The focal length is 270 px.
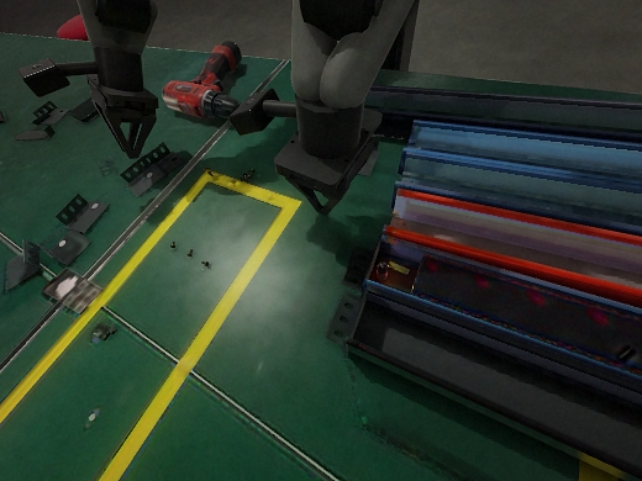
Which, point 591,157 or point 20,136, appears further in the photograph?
point 20,136

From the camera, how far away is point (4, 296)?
14.24 inches

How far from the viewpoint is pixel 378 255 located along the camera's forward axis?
0.34 metres

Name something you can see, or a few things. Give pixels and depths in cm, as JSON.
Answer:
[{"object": "long metal rail", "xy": [447, 105], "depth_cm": 44.1}, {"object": "red cordless drill", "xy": [183, 95], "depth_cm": 51.3}, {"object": "red-edged rail", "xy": [489, 236], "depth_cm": 33.6}, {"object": "blue rail", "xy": [558, 204], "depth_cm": 35.2}, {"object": "black rail", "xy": [437, 344], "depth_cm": 27.9}]

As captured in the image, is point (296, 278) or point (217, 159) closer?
point (296, 278)

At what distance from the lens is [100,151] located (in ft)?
1.74

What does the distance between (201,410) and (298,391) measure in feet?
0.34

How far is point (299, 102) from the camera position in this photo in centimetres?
22.4

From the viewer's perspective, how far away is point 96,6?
0.989ft

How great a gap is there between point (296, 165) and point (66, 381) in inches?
14.64

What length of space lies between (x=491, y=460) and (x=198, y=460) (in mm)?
261

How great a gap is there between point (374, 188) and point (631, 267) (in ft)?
0.88

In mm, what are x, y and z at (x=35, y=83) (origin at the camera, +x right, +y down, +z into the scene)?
(-343, -187, 307)

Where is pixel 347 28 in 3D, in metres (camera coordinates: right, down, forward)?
(0.015, -0.137, 0.193)

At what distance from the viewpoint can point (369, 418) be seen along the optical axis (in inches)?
9.88

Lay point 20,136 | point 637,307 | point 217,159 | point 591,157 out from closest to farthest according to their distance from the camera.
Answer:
point 637,307 < point 591,157 < point 217,159 < point 20,136

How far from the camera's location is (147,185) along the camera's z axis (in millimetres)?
451

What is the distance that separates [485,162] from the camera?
1.150ft
